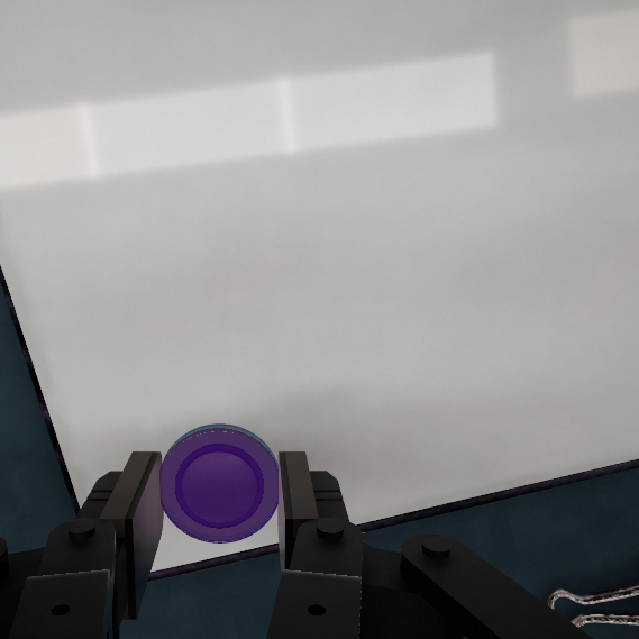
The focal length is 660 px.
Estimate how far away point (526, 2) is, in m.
0.191
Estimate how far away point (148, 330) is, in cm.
20.9
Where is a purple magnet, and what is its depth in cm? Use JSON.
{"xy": [236, 496], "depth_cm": 16.4}
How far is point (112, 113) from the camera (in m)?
0.197
